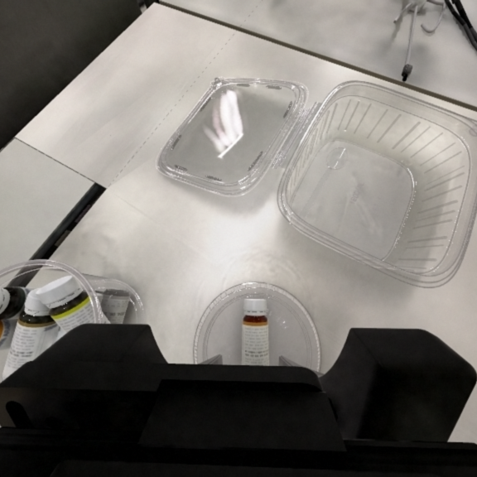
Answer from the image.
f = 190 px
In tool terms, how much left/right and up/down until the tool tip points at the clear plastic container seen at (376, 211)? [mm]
145 to the right, 95 up

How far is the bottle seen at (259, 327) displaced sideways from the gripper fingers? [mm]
8 to the right

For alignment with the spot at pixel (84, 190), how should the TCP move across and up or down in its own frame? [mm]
213 to the left, 118 up

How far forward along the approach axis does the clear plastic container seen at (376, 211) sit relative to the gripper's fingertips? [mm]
114

